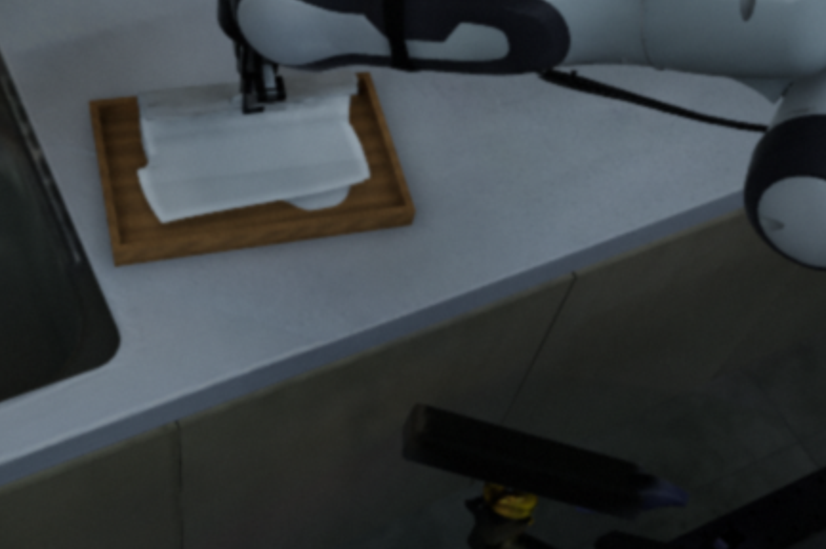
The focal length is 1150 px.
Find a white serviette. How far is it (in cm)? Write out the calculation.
Position in the image: (317, 157)
Endpoints: (147, 158), (357, 137)
Apparent size = sqrt((357 - 147)^2 + (158 - 137)^2) = 211 px
Real size ≈ 21.6 cm
Depth = focal length * real size / apparent size = 1150 * 21.6 / 211 = 117.7 cm
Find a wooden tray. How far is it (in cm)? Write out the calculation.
Position in the image: (201, 243)
Endpoints: (112, 254), (415, 212)
Apparent size = sqrt((415 - 112)^2 + (254 - 212)^2) = 306 px
Real size ≈ 30.0 cm
Depth = focal length * real size / apparent size = 1150 * 30.0 / 306 = 112.7 cm
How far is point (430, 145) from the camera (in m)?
1.24
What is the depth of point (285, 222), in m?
1.15
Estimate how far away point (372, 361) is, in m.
1.21
